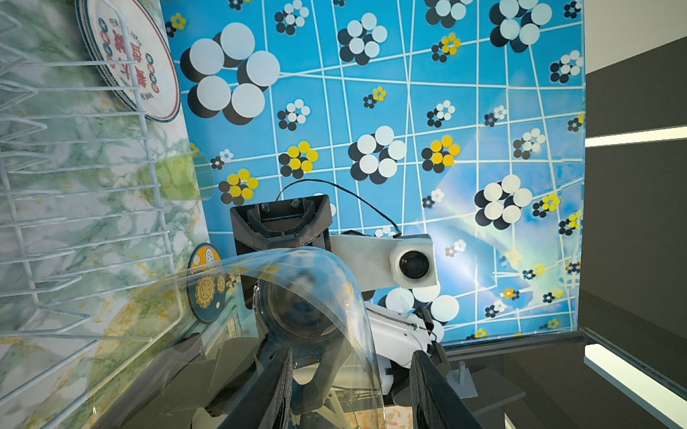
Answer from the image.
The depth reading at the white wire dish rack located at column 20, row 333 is 20.8 centimeters.
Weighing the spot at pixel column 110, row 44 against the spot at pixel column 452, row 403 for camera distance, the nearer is the spot at pixel column 452, row 403.
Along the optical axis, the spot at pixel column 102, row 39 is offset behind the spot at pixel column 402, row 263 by 18.4 centimeters.
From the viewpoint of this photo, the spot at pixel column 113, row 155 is 39.8 centimeters away.
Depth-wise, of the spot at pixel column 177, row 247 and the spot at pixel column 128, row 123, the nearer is the spot at pixel column 128, row 123.
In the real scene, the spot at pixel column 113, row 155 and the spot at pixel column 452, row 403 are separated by 50.0 centimeters, point to point.
